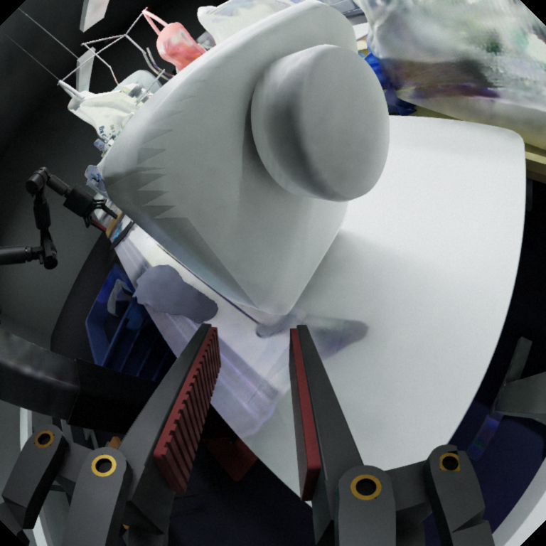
[request] Pick the nearer of the sewing machine handwheel near <324, 131> and point <141, 397>.
[reply] The nearer one is the sewing machine handwheel near <324, 131>.
[request] How far is the sewing machine handwheel near <324, 131> located from point <25, 389>? Round it.
[reply] Estimated: 30in.
[request] How much extra distance from the camera does point <25, 389> have compared with point <283, 281>? Round it.
[reply] Close to 7in.
[request] Can you measure point <246, 41> to point <68, 362>? Round it.
[reply] I get 32in.
